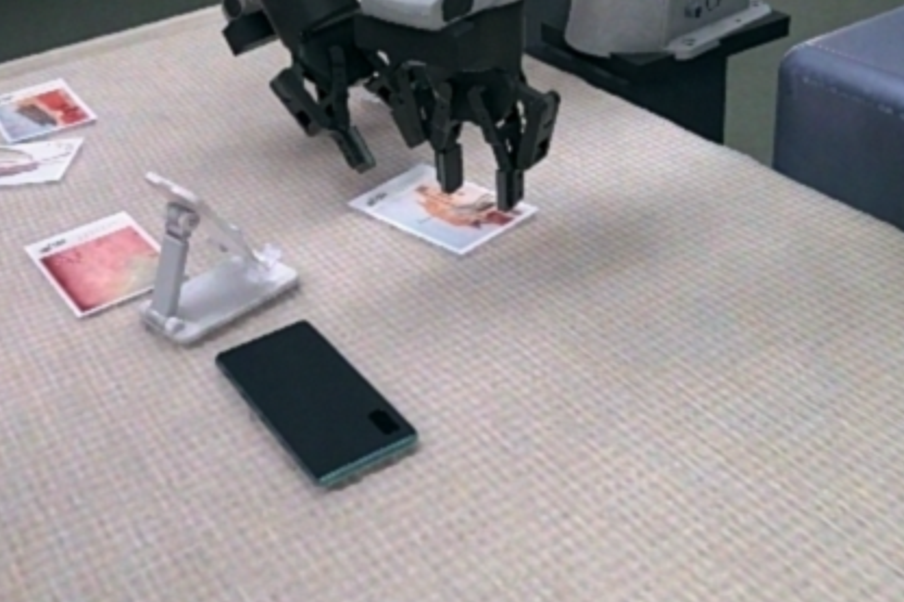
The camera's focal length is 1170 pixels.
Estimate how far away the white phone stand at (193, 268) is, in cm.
87.8
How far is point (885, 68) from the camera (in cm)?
107.8
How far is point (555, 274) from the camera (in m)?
0.879
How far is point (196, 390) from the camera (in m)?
0.793
